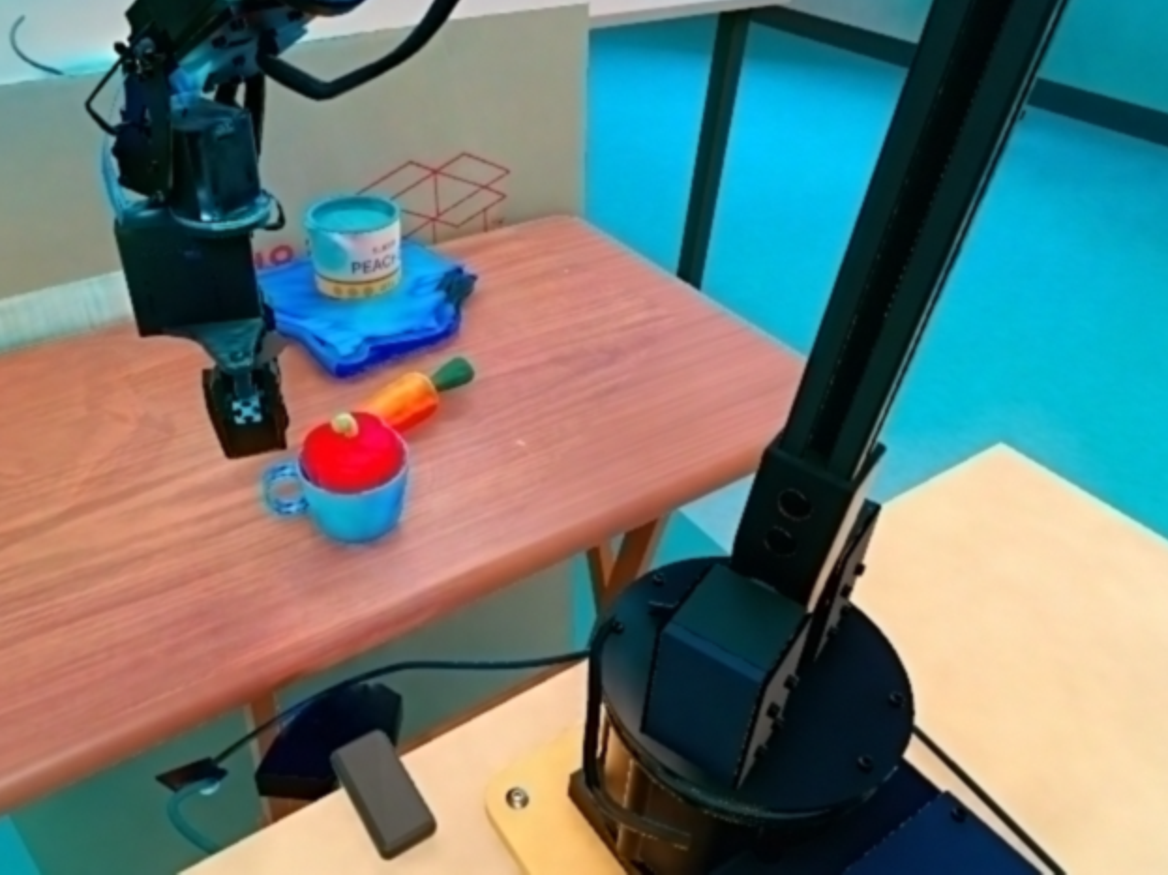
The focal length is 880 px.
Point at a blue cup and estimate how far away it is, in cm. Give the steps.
Pixel: (374, 504)
Edges: (262, 499), (404, 489)
Size in pixels = √((404 - 262)² + (499 - 489)²) = 142 px
Physical size ≈ 6.9 cm
Depth = focal length × physical size / size in pixels = 880 × 6.9 / 142 = 42.8 cm
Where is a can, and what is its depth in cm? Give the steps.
Pixel: (353, 268)
Edges: (313, 265), (401, 256)
Size in pixels = √((401 - 313)² + (265 - 256)²) = 88 px
Physical size ≈ 6.1 cm
Depth = focal length × physical size / size in pixels = 880 × 6.1 / 88 = 61.0 cm
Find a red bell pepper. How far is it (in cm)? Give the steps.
Pixel: (353, 439)
Edges: (301, 452), (404, 452)
Size in pixels = 404 - 301 = 103 px
Physical size ≈ 4.9 cm
Depth = focal length × physical size / size in pixels = 880 × 4.9 / 103 = 41.9 cm
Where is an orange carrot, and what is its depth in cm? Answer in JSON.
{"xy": [409, 411], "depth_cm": 50.7}
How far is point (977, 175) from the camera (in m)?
0.171
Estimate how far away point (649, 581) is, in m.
0.317
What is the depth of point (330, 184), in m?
0.659
